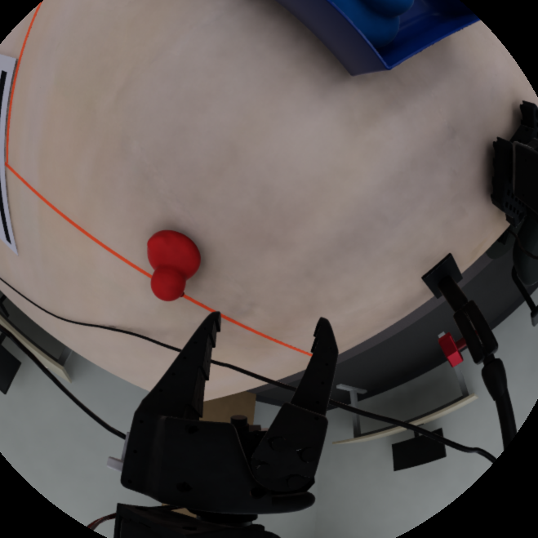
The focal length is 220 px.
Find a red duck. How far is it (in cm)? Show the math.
Position in the image: (172, 255)
Edges: (173, 230), (173, 300)
Size in the image = 300 - 230 = 70 px
Real size ~ 5.2 cm
Depth = focal length * real size / size in the image = 220 * 5.2 / 70 = 16.3 cm
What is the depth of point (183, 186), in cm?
14.4
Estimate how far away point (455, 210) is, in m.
0.126
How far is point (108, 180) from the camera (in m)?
0.144
